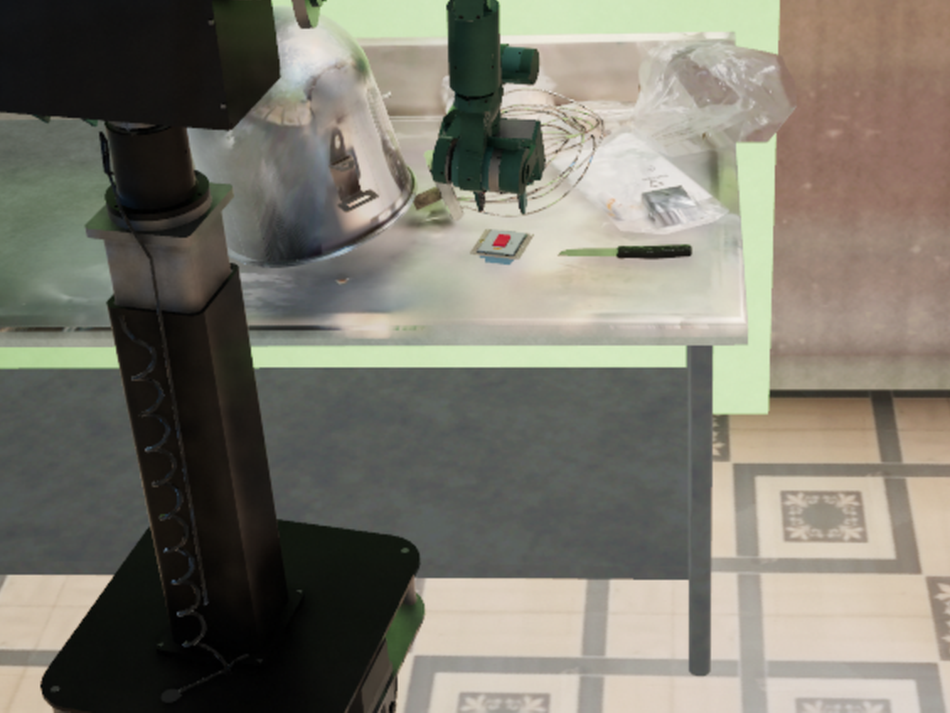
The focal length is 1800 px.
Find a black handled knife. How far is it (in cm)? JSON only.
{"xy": [679, 253], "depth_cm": 284.1}
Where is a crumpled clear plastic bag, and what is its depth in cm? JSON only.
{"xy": [671, 117], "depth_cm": 315.5}
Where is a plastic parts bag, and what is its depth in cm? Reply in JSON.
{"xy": [639, 182], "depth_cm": 304.3}
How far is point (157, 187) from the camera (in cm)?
228.4
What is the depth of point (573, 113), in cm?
317.9
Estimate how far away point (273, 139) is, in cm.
275.5
